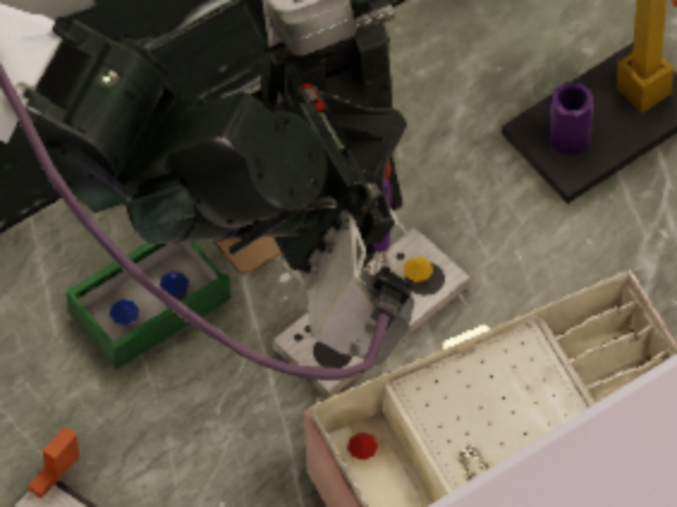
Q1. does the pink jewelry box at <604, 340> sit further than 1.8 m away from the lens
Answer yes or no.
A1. Yes.

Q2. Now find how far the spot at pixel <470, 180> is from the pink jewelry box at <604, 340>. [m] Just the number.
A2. 0.18

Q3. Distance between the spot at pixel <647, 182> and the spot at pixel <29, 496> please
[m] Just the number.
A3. 0.46

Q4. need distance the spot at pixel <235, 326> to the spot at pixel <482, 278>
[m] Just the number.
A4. 0.16

